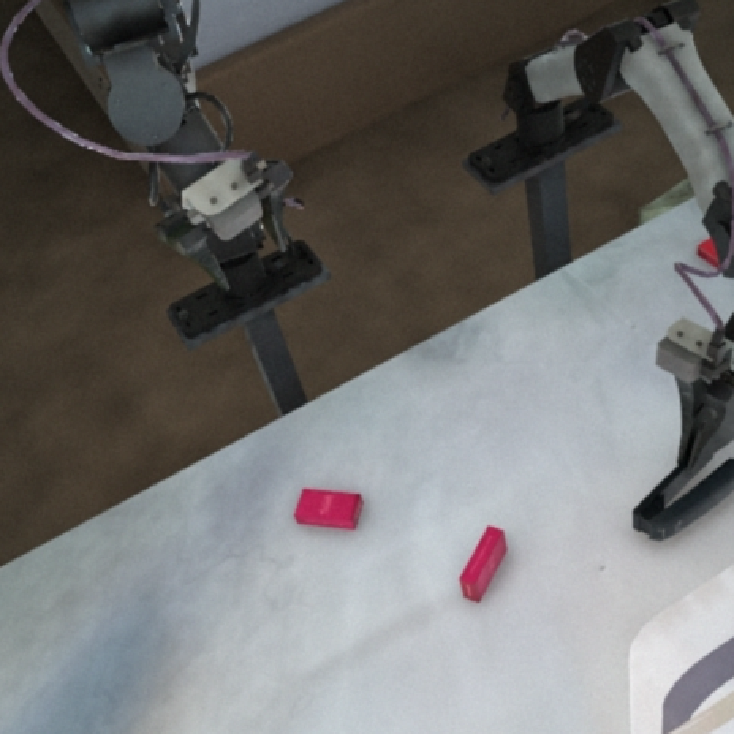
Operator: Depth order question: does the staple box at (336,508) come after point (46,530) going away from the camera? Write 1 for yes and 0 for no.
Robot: 0
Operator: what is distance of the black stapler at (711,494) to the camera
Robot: 102 centimetres
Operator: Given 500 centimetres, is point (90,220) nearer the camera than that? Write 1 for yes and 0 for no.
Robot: 1
